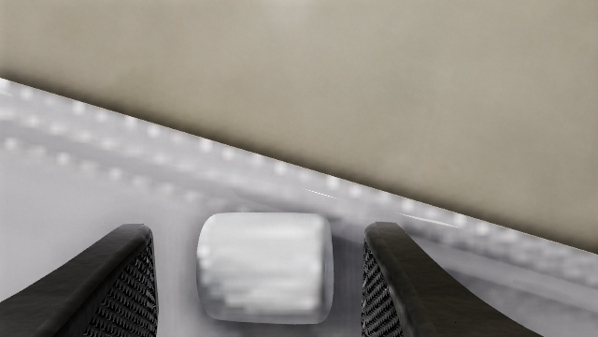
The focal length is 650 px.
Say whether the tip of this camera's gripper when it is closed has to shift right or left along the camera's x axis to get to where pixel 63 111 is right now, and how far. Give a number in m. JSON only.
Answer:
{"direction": "left", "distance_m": 0.038}

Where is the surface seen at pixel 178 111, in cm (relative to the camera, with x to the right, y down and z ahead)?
(-2.6, -1.2, 13.7)

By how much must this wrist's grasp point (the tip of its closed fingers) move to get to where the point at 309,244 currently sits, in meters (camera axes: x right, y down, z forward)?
(0.009, -0.005, -0.008)

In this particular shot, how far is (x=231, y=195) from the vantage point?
0.131 meters

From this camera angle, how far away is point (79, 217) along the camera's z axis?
13.6 cm

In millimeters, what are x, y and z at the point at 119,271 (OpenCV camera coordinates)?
(-27, 16, 99)

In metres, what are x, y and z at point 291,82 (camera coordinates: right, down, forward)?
(-0.001, -0.018, 0.137)

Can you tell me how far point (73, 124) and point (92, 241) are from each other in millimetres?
27

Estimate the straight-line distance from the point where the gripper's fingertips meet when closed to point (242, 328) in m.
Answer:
0.023

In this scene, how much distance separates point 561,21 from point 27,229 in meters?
0.120

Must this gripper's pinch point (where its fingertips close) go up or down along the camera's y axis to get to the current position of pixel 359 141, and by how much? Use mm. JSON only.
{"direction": "up", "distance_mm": 24}

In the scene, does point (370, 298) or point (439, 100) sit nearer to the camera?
point (370, 298)

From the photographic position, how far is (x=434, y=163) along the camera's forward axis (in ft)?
0.456

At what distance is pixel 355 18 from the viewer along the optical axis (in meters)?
0.135

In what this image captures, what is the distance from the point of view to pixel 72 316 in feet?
0.270

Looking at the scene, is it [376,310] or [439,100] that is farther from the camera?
[439,100]

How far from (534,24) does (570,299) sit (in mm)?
58

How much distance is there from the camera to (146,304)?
0.371ft

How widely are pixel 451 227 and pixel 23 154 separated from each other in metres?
0.088

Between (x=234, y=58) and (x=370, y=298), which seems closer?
(x=370, y=298)

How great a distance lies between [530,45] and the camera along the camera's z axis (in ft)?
0.447

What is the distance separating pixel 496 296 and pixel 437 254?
0.059ft

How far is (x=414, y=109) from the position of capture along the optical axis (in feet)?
0.452

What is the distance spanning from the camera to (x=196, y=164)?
0.412 ft
